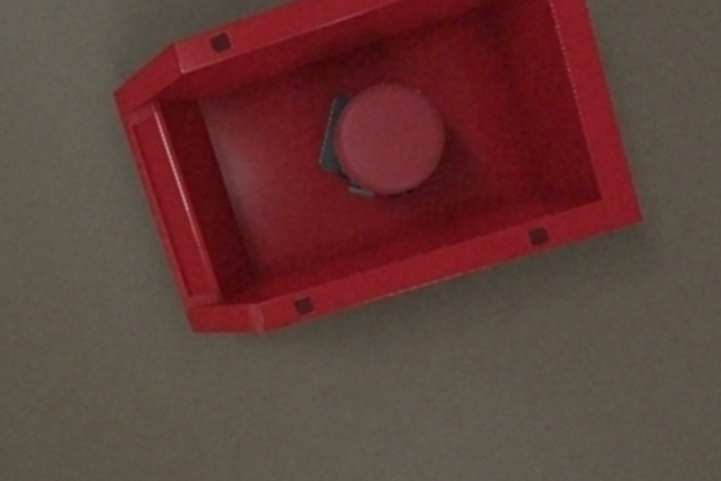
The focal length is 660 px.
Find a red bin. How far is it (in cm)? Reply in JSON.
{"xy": [520, 72], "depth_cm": 27.9}
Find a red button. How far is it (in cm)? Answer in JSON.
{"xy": [376, 147], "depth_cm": 23.9}
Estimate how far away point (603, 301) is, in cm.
31.2
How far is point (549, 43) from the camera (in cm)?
23.8
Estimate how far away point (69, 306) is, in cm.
33.0
